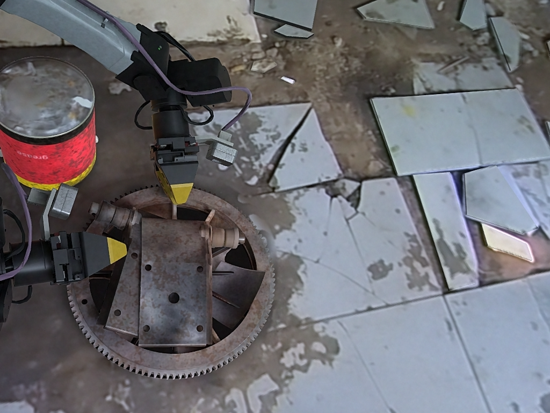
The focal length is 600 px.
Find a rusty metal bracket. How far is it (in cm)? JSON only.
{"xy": [168, 250], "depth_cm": 91.3}
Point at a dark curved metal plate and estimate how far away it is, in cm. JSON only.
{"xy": [242, 293], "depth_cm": 94.8}
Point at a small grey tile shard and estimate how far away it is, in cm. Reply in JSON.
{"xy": [294, 34], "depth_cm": 129.7}
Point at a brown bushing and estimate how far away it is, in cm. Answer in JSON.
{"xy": [219, 232], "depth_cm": 96.1}
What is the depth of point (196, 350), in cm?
90.4
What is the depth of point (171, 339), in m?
0.869
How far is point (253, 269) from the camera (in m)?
0.990
